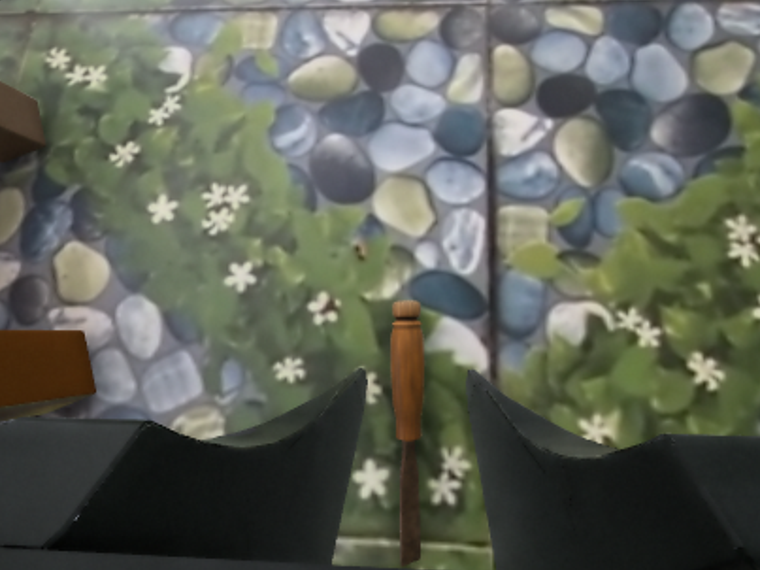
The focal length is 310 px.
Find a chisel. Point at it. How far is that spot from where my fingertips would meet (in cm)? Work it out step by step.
Where the fingertips would meet: at (415, 368), depth: about 14.0 cm
Chisel: at (400, 367), depth: about 18.3 cm
Forward = object depth - fingertip depth = 18.3 - 14.0 = 4.3 cm
Right of the fingertips: about -0.8 cm
Down from the fingertips: about 1.3 cm
Distance = sqrt(forward^2 + right^2 + down^2) = sqrt(4.3^2 + (-0.8)^2 + 1.3^2) = 4.6 cm
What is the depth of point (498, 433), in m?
0.089
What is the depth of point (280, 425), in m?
0.078
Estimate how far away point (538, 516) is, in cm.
6.2
